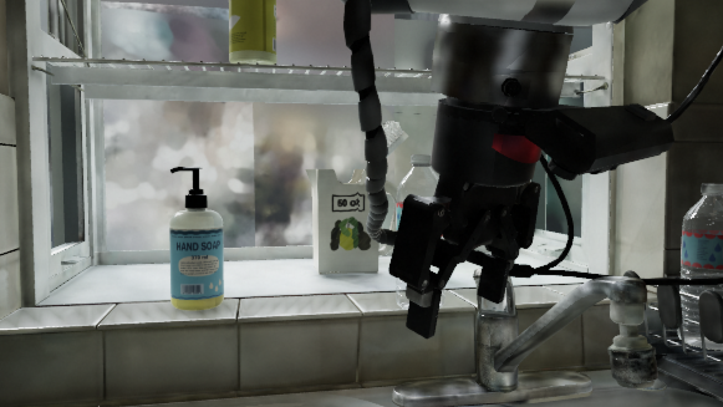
Query: What's the camera depth reading for the black dish rack near (x=712, y=320) (cm)?
Result: 61.4
Query: Is the silver faucet near (x=500, y=383) nearer to the camera than the spot at (x=502, y=54), or the other way round?
Result: spot at (x=502, y=54)
Query: Camera distance of the blue soap pump bottle near (x=205, y=285) (cm)?
Result: 71.4
Query: Please tell me the depth of the wire shelf near (x=123, y=81) as seen from the camera. [cm]
Result: 81.7
